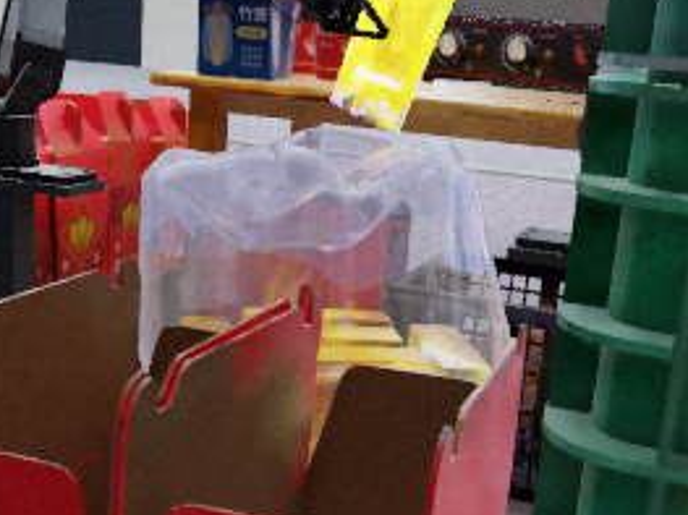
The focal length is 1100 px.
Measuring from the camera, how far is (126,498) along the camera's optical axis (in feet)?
1.578

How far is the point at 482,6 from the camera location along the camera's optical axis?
1.997 m

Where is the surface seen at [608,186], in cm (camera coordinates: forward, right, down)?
(28.7, 6.8, -1.8)

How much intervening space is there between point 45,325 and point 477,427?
0.304m

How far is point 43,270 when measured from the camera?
1685mm

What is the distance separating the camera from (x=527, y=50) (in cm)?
169.0

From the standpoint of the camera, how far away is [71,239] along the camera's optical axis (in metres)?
1.731

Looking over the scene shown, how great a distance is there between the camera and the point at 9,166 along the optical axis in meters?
1.251

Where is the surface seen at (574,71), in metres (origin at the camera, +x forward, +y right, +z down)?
(1.688, 0.345, -0.277)

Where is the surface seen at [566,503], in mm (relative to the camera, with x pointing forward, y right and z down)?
(329, 67, 74)

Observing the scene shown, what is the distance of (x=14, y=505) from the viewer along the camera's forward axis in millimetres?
534

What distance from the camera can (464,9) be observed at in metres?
2.009

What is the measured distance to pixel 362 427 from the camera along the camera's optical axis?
0.734 m
